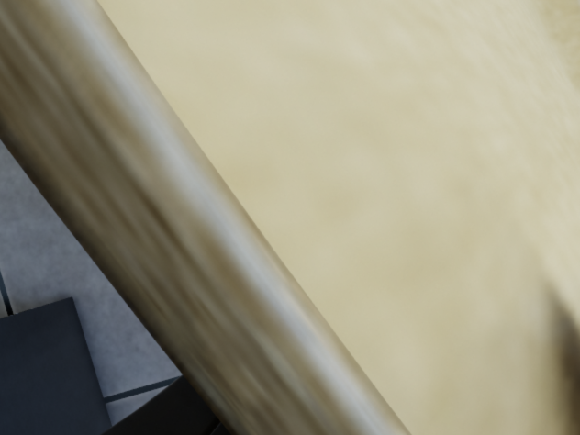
**distance from camera to the spot at (342, 194)? (Unit: cm)**
6.7

**Tell me the distance between the camera and the spot at (462, 320). (Unit: cm)**
7.5

**With the spot at (244, 29) as zero, what's the depth of the spot at (478, 266)? (Unit: cm)**
2.1

**What is the depth value of the spot at (382, 19)? (Unit: cm)**
10.8

**Give the depth of the spot at (416, 425) relative to the camera. (Unit: cm)**
5.7

